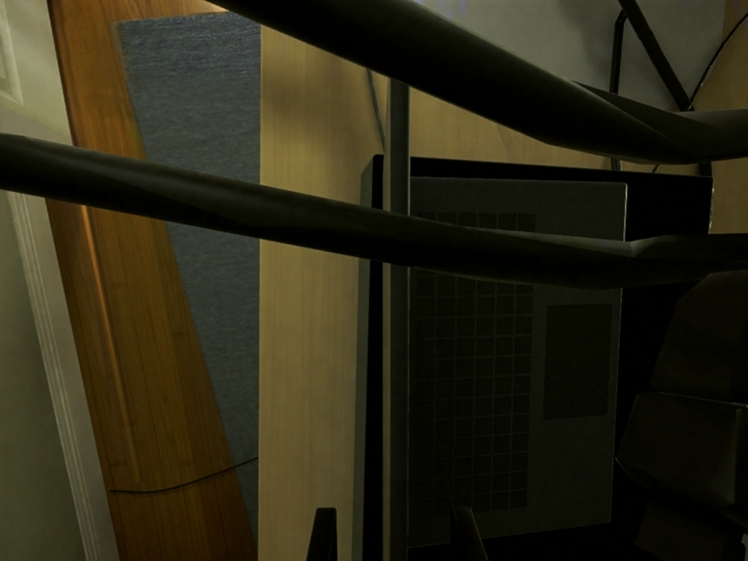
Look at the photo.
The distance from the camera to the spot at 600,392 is 38.5 centimetres.
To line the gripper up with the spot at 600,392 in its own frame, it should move 21.3 centimetres right and 3.3 centimetres down.
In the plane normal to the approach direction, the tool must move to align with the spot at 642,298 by 26.5 centimetres right and 5.6 centimetres up.
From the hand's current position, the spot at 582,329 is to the right.
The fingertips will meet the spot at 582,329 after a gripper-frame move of 19.1 centimetres right, 3.0 centimetres up and 22.8 centimetres forward.
